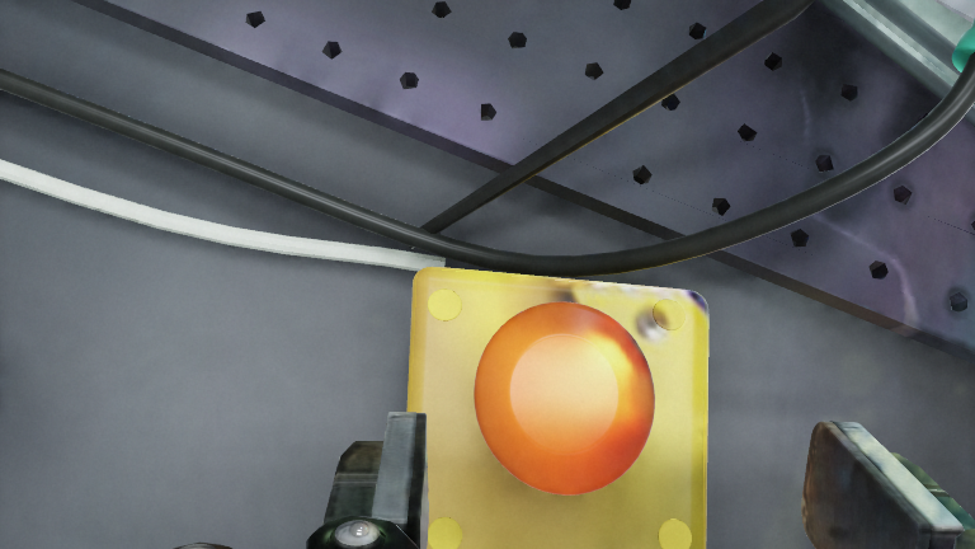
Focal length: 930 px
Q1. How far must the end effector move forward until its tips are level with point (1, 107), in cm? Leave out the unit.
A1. 14.3

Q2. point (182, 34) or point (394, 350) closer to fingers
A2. point (394, 350)

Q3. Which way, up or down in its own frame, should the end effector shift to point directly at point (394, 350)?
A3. down

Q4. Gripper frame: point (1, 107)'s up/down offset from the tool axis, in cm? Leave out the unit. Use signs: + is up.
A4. +4.7

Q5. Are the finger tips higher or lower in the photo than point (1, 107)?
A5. Lower

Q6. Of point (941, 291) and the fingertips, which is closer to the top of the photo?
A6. Point (941, 291)

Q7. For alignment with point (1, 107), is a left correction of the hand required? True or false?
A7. True

